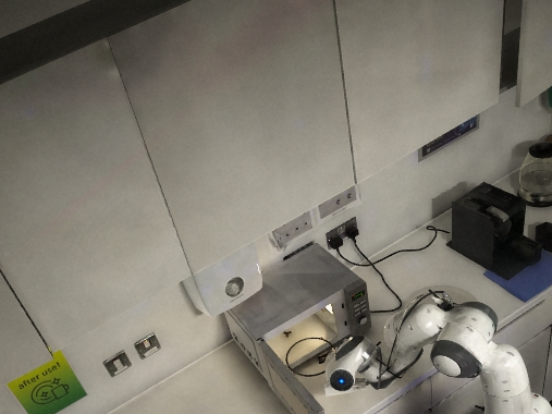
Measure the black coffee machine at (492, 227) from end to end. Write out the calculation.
Actual size ~ 36.8 cm
Opposite edges: (451, 204), (541, 254)
Apparent size = sqrt((541 - 451)**2 + (254 - 204)**2) = 103 px
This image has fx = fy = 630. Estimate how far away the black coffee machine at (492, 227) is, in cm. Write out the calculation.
Distance = focal length * actual size / apparent size = 630 * 36.8 / 103 = 225.1 cm
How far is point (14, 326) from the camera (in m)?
1.60
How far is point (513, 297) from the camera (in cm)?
228.8
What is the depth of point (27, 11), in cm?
154.9
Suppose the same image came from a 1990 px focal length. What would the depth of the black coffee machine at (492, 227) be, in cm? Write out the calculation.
Distance = focal length * actual size / apparent size = 1990 * 36.8 / 103 = 711.0 cm
